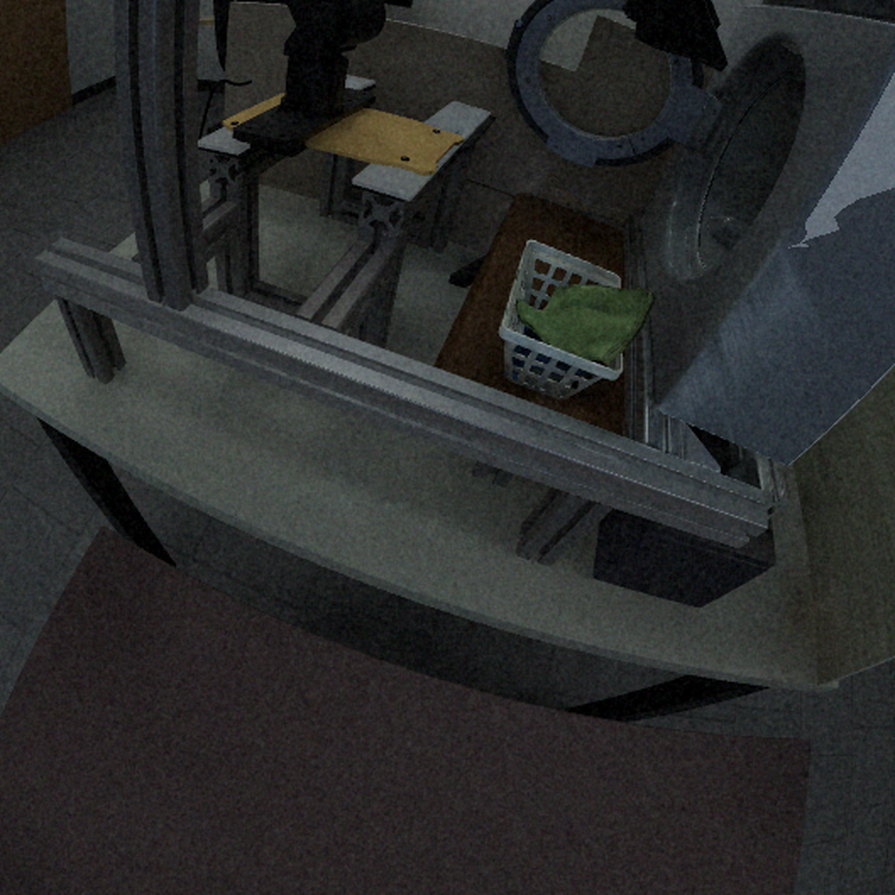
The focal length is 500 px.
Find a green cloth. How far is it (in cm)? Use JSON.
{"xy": [591, 322], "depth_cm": 38.7}
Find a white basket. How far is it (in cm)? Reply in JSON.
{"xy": [542, 251], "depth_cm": 45.5}
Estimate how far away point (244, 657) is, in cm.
34.0
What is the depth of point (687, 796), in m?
0.327
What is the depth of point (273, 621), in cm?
36.6
